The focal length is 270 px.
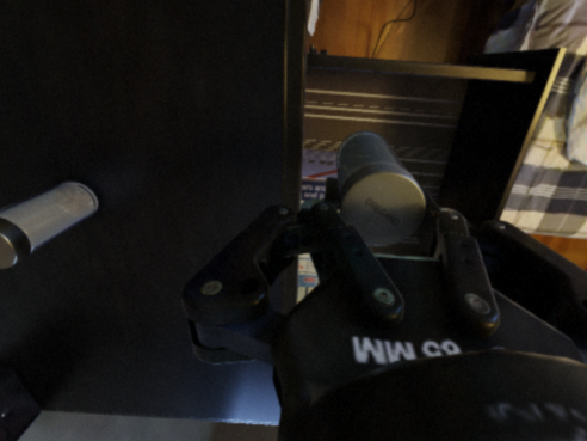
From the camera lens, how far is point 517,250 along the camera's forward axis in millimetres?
99

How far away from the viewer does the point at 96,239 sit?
0.362 meters

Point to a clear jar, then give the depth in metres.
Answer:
(366, 149), 0.154 metres

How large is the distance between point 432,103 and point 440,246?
0.391 metres

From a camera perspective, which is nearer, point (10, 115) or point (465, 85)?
point (10, 115)

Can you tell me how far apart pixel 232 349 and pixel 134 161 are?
0.276 m

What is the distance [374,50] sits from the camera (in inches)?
44.98

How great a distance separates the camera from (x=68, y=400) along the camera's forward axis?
0.566 m

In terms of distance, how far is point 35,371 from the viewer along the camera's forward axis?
52.7cm

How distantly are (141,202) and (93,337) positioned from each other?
0.862ft

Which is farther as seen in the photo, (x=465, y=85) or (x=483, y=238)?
(x=465, y=85)

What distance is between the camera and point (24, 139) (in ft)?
0.994

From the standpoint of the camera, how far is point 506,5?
0.662 m

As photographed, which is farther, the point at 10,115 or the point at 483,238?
the point at 10,115

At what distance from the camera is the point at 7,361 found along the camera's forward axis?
520 mm

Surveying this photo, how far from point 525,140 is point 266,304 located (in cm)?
33.4

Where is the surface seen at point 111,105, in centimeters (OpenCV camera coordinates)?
(-16.9, -11.5, 27.0)

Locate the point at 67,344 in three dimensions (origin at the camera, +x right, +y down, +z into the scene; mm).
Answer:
(-327, 175, 480)
